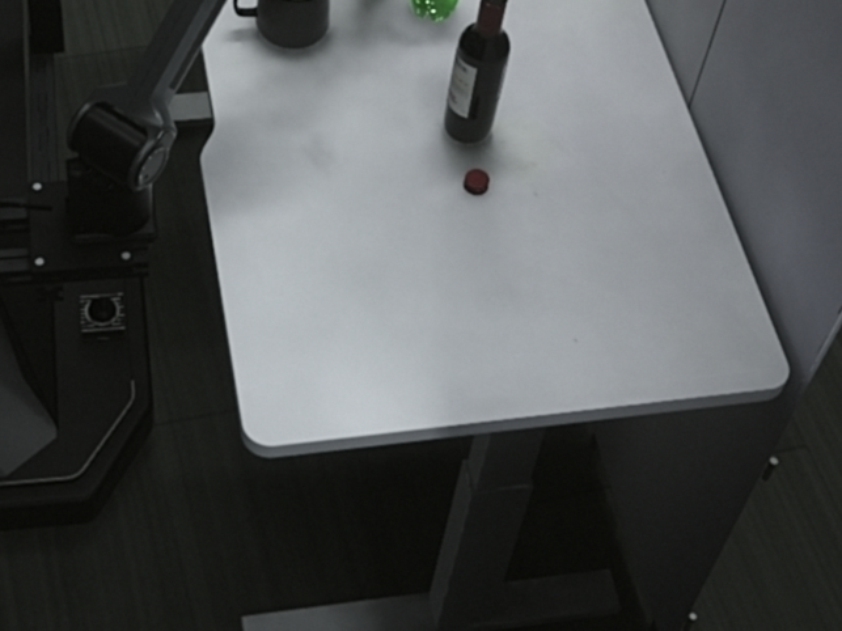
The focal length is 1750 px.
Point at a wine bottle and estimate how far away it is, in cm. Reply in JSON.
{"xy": [466, 118], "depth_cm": 205.4}
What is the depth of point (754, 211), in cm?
199.5
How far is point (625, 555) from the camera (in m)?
2.579
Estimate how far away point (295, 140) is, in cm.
208.4
